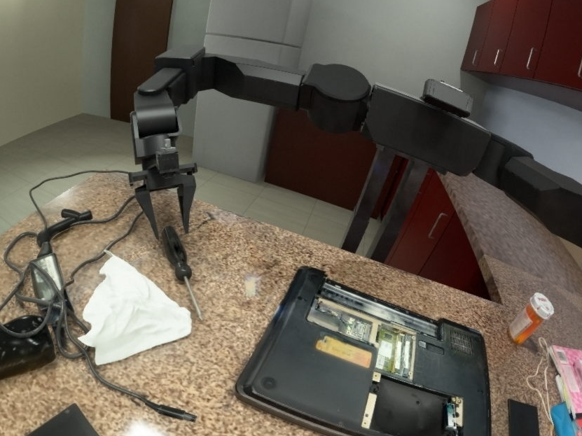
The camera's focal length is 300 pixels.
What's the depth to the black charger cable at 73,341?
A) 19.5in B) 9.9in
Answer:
B) 9.9in
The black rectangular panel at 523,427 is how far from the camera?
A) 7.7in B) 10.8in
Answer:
B) 10.8in
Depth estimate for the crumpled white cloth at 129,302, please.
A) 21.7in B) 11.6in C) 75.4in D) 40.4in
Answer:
B) 11.6in
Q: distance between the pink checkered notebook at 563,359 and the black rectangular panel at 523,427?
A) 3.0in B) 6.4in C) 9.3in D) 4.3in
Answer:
C) 9.3in
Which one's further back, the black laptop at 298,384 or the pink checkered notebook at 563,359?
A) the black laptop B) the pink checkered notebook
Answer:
B) the pink checkered notebook
